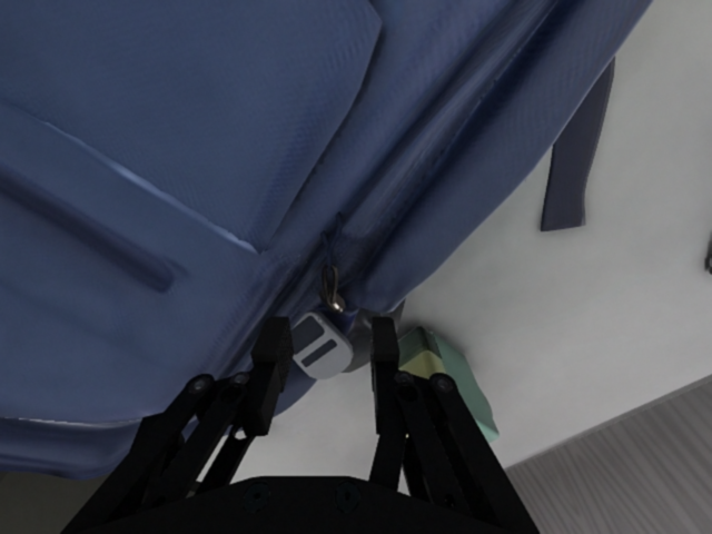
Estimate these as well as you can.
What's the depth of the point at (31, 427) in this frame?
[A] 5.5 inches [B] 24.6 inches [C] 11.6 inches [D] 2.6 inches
A
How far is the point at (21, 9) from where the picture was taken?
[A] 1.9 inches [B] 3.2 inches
B
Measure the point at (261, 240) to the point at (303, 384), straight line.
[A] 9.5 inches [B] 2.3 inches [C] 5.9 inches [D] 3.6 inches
D
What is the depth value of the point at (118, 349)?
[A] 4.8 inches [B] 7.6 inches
A
